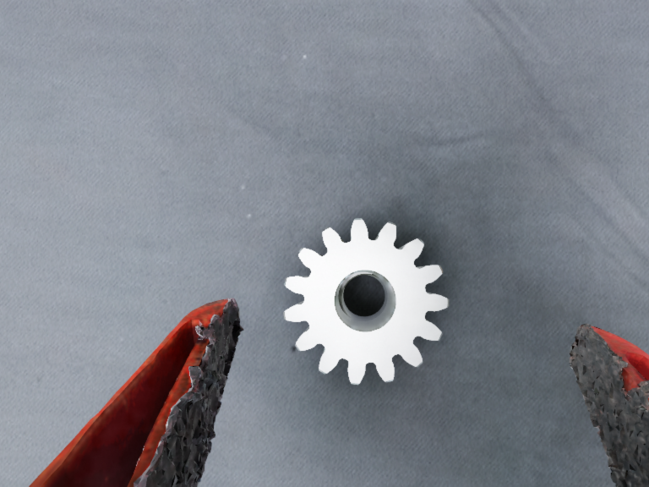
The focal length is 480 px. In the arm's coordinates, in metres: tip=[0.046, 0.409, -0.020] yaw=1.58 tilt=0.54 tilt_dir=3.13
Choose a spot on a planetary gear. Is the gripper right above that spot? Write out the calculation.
Planetary gear: pixel (355, 253)
Where the gripper would land: (397, 330)
Gap right in the image ≈ -0.012 m
Gap up in the image ≈ 0.018 m
Image right, in the arm's axes = (cos(yaw), sin(yaw)) = (cos(1.58), sin(1.58)) = (-0.009, 1.000)
Image up, in the arm's axes = (-sin(yaw), cos(yaw)) = (-1.000, -0.009)
Move = gap right · image right + gap up · image up = -0.012 · (-0.009, 1.000) + 0.018 · (-1.000, -0.009) = (-0.018, -0.012) m
Goal = tip + move = (0.046, 0.409) + (-0.018, -0.012) = (0.028, 0.397) m
Distance to move = √((-0.018)² + (-0.012)²) = 0.022 m
Lined up (within 0.02 m)? 0.022 ≥ 0.02, so no
